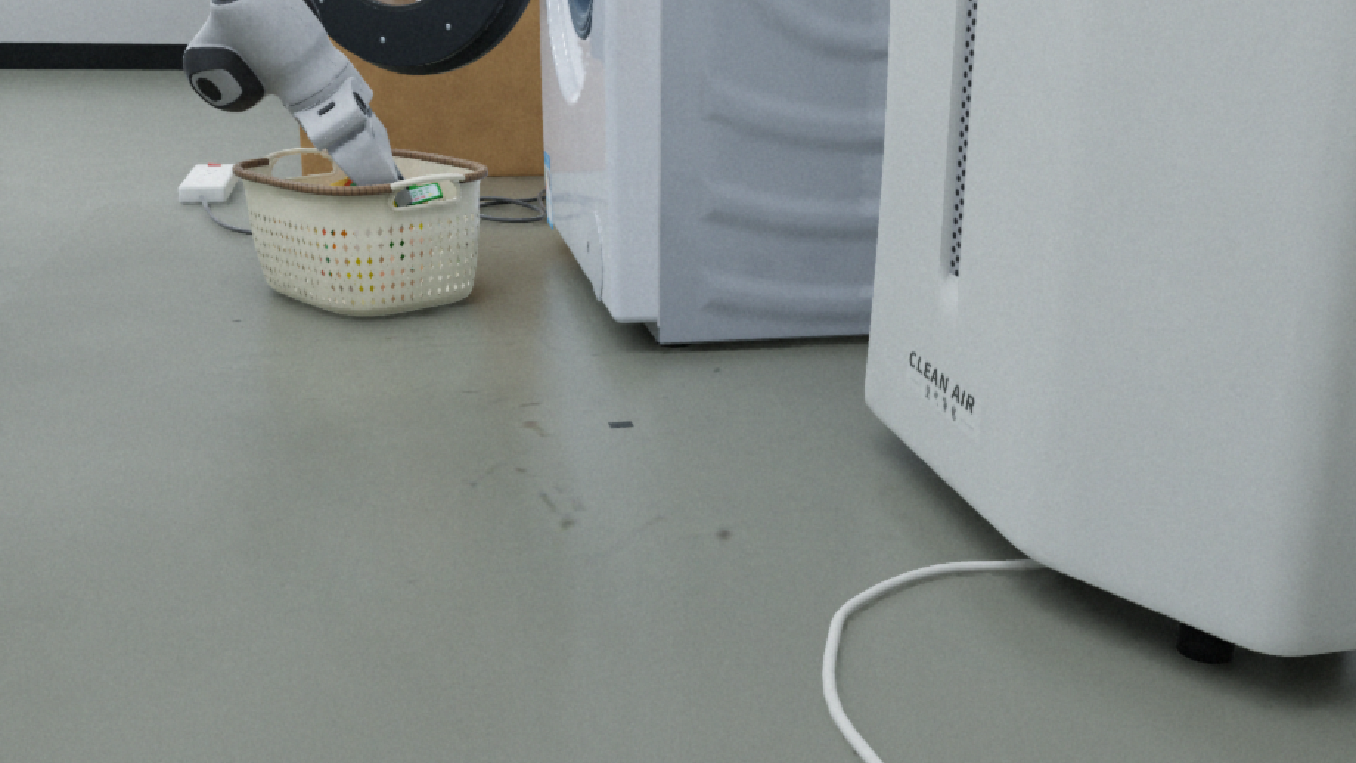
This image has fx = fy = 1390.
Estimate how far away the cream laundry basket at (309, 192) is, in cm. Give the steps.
Real span ≈ 26.6 cm
Opposite edges: (252, 230), (479, 234)
Apparent span = √((479 − 252)² + (234 − 230)²) = 227 px
Depth = focal length × real span ÷ apparent span = 1390 × 26.6 ÷ 227 = 162.9 cm
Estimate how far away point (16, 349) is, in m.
1.42
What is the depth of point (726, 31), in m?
1.38
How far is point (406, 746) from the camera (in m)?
0.74
